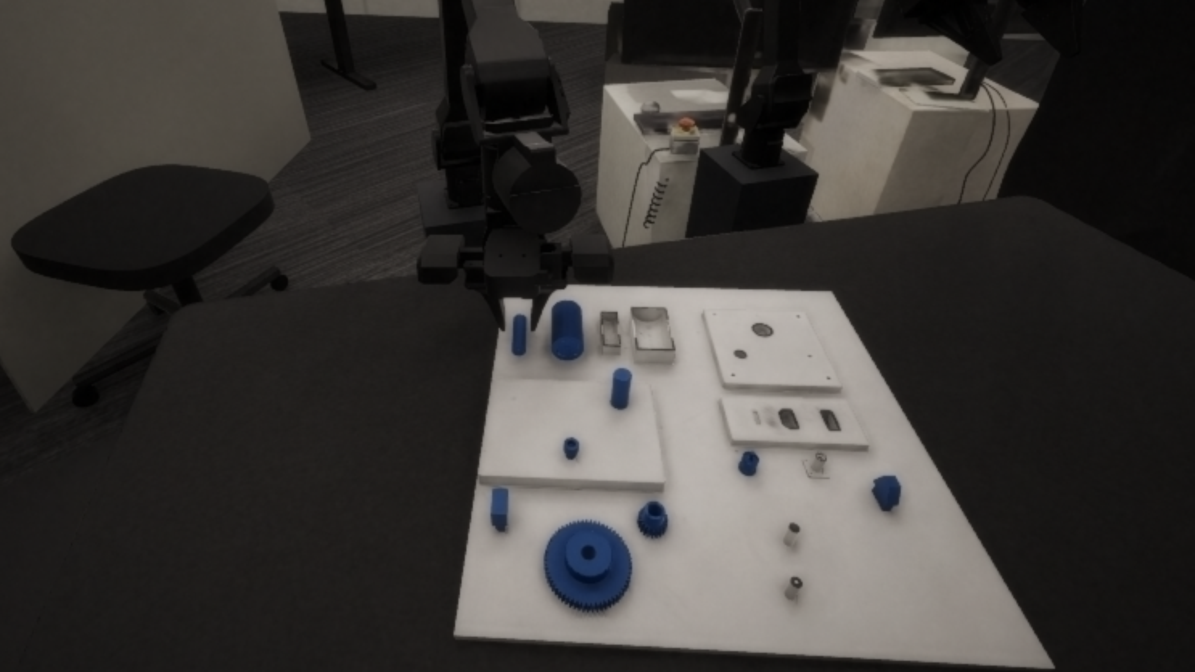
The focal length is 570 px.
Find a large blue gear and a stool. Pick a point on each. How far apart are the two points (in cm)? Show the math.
Large blue gear: at (583, 565), depth ≈ 39.7 cm
Stool: at (90, 241), depth ≈ 127.4 cm
Difference in the image plane ≈ 104.9 cm
Depth difference = 127.4 − 39.7 = 87.7 cm
Total distance = √(difference in the image plane² + depth difference²) = √(104.9² + 87.7²) = 136.7 cm
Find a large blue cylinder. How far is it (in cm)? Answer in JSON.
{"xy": [565, 349], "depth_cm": 57.6}
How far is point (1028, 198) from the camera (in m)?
0.86
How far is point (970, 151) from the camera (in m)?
1.76
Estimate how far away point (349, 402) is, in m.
0.55
